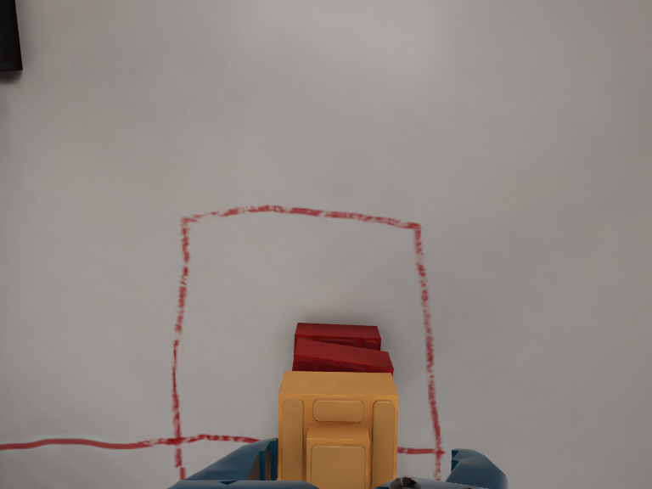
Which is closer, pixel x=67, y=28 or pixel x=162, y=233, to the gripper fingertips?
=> pixel x=162, y=233
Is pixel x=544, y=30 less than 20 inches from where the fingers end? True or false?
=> true
